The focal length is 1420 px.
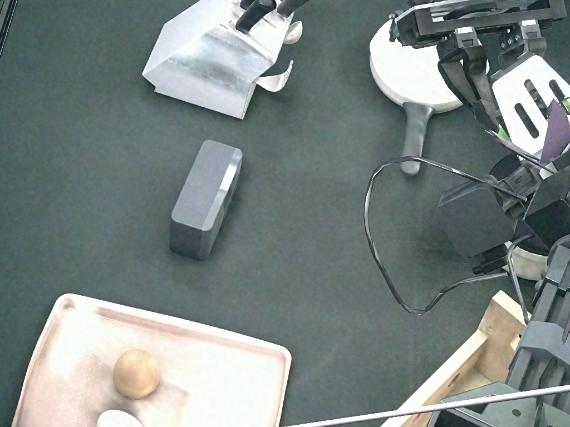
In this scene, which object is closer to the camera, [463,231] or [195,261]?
[463,231]

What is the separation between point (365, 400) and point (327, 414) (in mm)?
38

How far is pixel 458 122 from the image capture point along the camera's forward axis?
1.44 m

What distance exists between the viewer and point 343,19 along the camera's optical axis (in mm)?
1491

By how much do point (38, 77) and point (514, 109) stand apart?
1.808ft

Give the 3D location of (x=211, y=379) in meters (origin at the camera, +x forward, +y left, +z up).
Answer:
(1.250, 0.065, -0.147)

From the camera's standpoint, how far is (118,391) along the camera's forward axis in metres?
1.23

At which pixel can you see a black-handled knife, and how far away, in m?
(248, 18), 1.285 m

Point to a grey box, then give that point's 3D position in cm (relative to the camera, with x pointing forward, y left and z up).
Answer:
[204,195], at (128.9, 7.4, 1.6)

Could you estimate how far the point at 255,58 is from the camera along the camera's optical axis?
132.4 centimetres

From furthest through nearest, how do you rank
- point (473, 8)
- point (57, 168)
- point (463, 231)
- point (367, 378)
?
1. point (57, 168)
2. point (367, 378)
3. point (473, 8)
4. point (463, 231)

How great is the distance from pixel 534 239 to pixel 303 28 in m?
0.36

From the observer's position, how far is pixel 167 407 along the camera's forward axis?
1231mm

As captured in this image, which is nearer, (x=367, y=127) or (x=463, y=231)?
(x=463, y=231)

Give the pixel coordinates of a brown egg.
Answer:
(144, 377)

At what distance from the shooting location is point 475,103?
3.958ft

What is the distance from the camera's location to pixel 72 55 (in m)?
1.43

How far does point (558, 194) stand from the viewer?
87.0cm

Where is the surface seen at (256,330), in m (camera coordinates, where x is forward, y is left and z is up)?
(1.284, 0.025, -0.106)

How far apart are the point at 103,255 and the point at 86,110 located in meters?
0.17

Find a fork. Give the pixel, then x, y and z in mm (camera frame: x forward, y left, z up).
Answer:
[271,83], at (1351, 13, 124)
